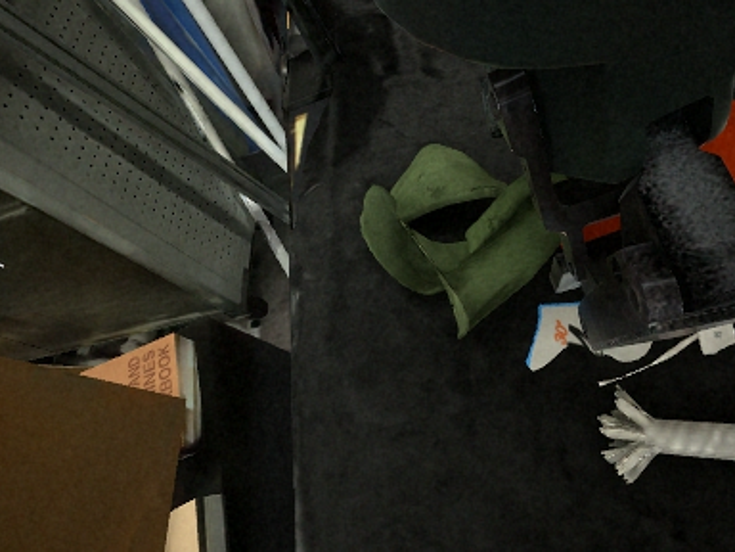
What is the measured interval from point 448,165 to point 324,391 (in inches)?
5.19

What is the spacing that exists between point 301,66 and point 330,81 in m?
0.04

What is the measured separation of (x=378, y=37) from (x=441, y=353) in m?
0.25

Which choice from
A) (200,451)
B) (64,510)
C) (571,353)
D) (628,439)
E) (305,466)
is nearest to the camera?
(628,439)

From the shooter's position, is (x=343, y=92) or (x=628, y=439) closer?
(x=628, y=439)

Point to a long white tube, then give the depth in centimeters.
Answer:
(125, 4), 88.6 centimeters

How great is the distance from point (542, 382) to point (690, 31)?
0.501 ft

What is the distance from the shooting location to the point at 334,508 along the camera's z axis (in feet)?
0.61

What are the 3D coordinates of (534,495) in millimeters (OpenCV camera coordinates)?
(66, 86, 158)

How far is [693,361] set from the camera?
15.5cm

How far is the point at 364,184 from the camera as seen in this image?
260 mm

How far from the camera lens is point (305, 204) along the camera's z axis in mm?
275

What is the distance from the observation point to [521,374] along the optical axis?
0.587 ft

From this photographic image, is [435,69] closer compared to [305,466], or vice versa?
[305,466]

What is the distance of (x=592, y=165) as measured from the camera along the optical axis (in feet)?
0.24

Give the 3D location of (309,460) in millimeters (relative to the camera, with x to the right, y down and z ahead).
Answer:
(-27, 88, 201)

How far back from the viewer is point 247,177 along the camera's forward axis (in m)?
1.06

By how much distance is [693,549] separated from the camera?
132 mm
